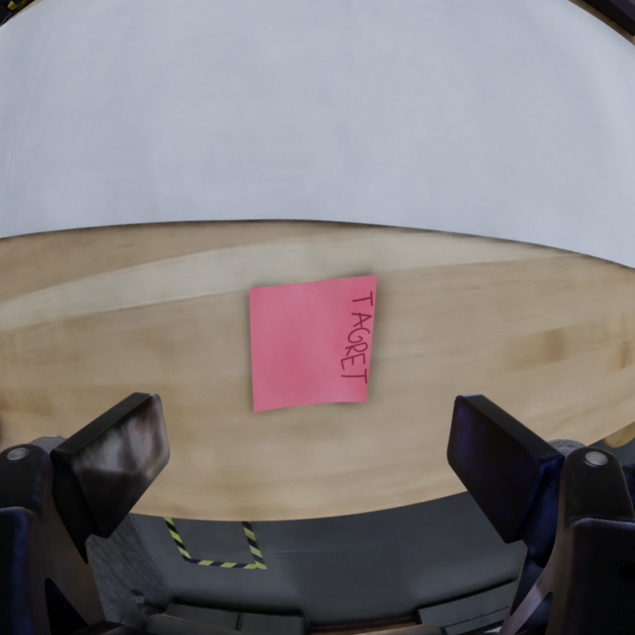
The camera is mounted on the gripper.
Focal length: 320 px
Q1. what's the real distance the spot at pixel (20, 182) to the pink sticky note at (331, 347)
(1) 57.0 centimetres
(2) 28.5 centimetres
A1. (2) 28.5 centimetres

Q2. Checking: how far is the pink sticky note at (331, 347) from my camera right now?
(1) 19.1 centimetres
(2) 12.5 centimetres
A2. (1) 19.1 centimetres

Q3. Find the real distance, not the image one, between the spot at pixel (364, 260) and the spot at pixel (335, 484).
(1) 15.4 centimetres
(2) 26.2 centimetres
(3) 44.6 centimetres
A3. (1) 15.4 centimetres

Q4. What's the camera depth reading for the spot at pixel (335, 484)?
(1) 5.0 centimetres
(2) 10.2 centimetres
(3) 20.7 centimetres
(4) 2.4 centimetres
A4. (3) 20.7 centimetres

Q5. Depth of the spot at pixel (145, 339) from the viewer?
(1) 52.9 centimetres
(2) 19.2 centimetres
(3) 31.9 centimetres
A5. (2) 19.2 centimetres

